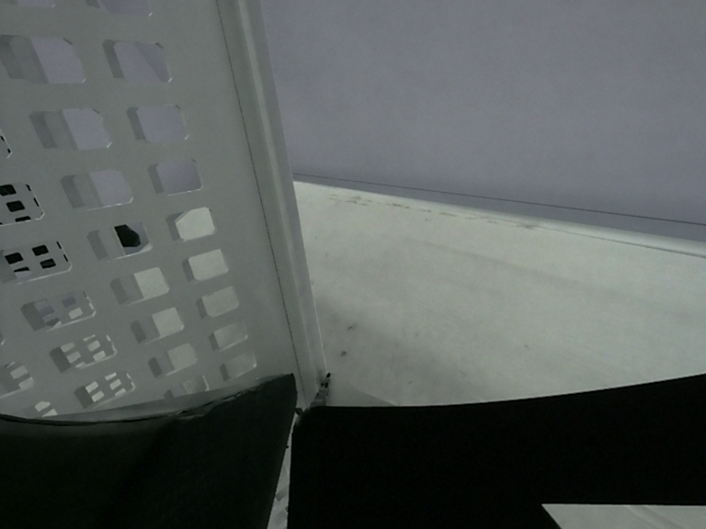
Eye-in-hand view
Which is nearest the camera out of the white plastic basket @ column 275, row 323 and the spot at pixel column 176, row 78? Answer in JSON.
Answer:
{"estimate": "spot at pixel column 176, row 78"}
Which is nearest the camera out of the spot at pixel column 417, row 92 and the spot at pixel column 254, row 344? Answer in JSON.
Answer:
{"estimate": "spot at pixel column 254, row 344"}
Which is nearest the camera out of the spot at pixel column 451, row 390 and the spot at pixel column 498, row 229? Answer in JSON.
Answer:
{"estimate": "spot at pixel column 451, row 390"}
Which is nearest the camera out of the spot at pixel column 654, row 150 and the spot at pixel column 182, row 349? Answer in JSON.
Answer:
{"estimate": "spot at pixel column 654, row 150"}
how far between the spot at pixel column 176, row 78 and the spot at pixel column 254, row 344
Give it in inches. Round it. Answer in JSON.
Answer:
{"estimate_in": 3}
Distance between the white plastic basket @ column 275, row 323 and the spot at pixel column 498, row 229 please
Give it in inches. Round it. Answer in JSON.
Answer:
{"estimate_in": 11}
